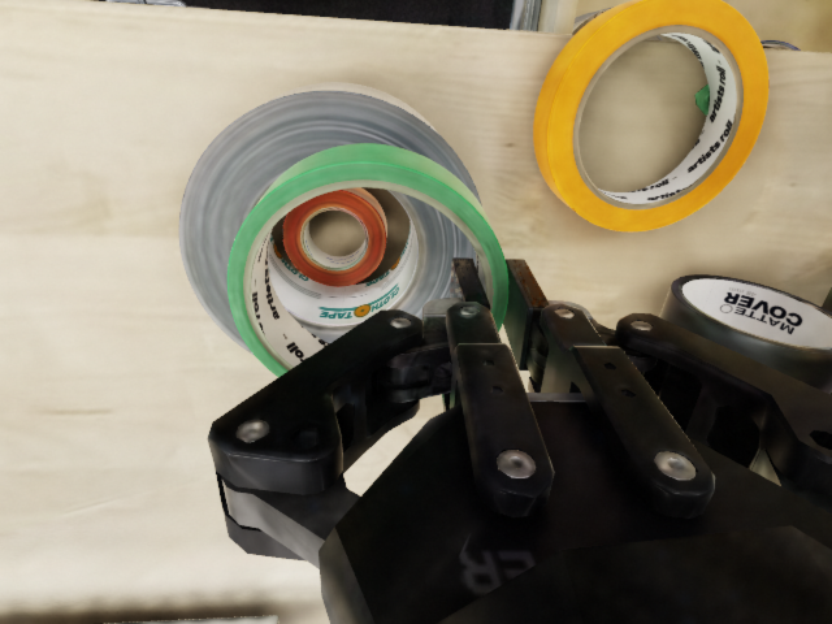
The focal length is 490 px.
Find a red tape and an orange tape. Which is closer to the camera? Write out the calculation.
Red tape: at (330, 265), depth ~ 26.3 cm
Orange tape: at (714, 35), depth ~ 21.6 cm
Depths: 21.6 < 26.3
Closer: orange tape
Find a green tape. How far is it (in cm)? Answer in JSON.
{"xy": [427, 176], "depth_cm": 13.9}
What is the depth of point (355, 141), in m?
0.203
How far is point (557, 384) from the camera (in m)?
0.116
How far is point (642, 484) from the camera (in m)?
0.076
